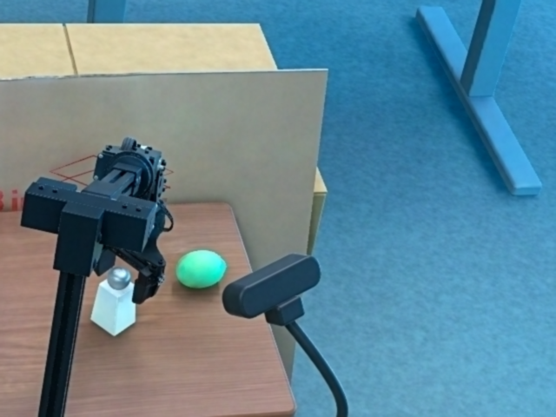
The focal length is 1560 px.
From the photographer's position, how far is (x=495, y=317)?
2.871 m

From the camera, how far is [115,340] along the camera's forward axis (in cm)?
169.5

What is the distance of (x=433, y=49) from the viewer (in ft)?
11.585

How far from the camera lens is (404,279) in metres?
2.913

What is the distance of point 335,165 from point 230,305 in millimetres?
1898

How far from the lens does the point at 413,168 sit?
10.441 ft

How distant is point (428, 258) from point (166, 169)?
1.185 metres

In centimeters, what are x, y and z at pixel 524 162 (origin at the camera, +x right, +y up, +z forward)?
(50.7, 9.4, 320.9)

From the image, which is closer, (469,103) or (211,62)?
(211,62)

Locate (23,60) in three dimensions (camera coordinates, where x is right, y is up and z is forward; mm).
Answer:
(-338, 196, 2067)

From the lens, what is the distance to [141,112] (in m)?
1.828

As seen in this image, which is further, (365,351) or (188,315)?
(365,351)

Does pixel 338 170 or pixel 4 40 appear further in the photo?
pixel 338 170

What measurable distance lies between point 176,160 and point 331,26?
1735 mm

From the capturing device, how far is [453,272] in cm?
295.1

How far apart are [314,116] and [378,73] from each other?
1557 millimetres

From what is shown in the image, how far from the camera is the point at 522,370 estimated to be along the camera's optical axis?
2773mm
